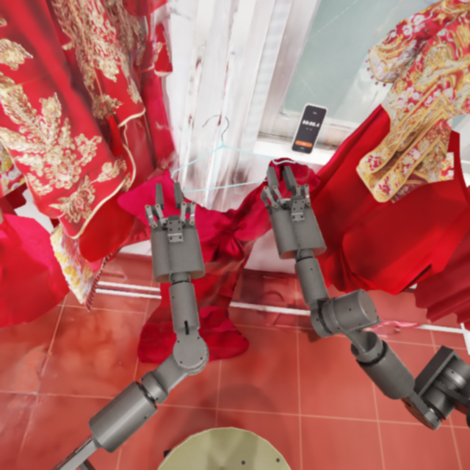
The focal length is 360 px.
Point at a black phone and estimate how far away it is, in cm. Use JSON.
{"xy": [304, 136], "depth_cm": 120.9}
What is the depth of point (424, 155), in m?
0.752
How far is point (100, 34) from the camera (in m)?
0.606
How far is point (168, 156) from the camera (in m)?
1.115
